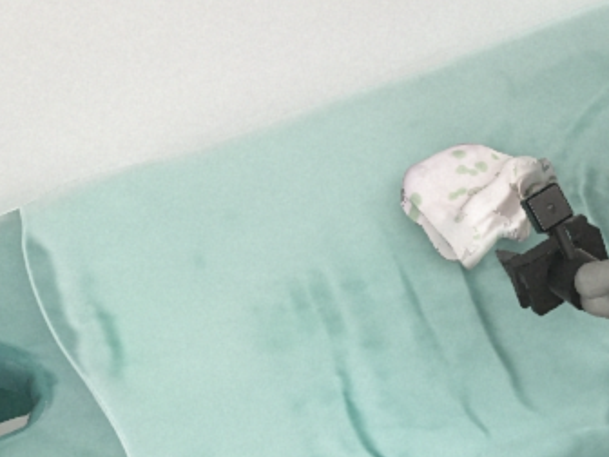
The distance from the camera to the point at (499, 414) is 1.58 meters.
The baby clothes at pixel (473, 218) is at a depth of 1.68 meters.
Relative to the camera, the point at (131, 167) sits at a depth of 1.90 meters.
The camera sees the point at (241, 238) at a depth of 1.78 meters.
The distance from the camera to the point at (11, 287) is 1.80 meters.
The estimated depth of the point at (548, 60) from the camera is 1.89 meters.
